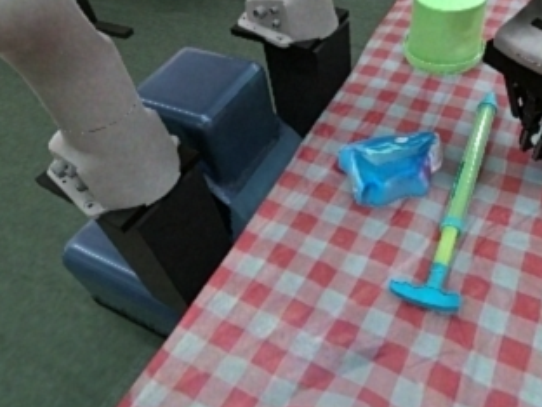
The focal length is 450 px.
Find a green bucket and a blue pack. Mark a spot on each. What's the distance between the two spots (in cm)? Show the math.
Green bucket: pixel (454, 51), depth ≈ 79.4 cm
Blue pack: pixel (384, 181), depth ≈ 62.2 cm
Difference in the image plane ≈ 27.5 cm
Depth difference = 79.4 - 62.2 = 17.2 cm
Distance = √(difference in the image plane² + depth difference²) = √(27.5² + 17.2²) = 32.4 cm
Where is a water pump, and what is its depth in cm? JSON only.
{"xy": [431, 293], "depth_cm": 52.3}
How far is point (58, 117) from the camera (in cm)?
55.6
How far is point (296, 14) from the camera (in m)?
0.89
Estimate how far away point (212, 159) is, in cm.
82.0
